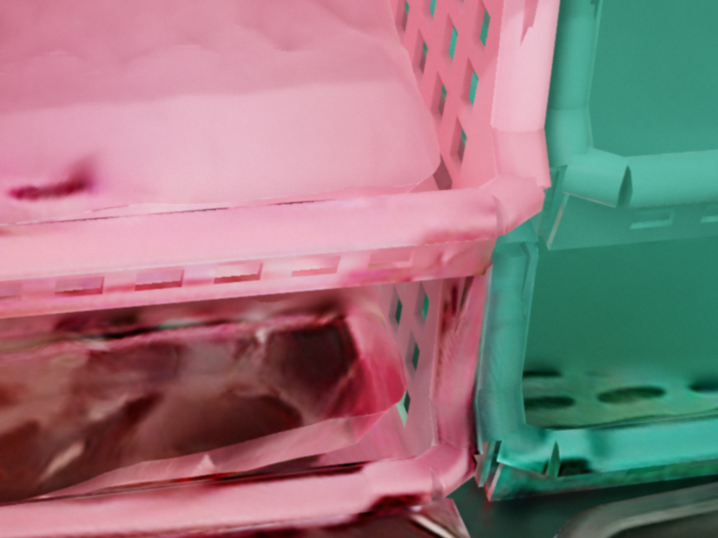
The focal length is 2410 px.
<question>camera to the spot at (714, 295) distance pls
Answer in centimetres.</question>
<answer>104 cm</answer>
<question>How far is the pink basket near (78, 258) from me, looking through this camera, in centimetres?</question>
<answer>75 cm</answer>
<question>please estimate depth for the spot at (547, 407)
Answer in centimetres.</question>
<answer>98 cm</answer>
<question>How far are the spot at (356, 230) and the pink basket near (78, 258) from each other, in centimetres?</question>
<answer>9 cm</answer>
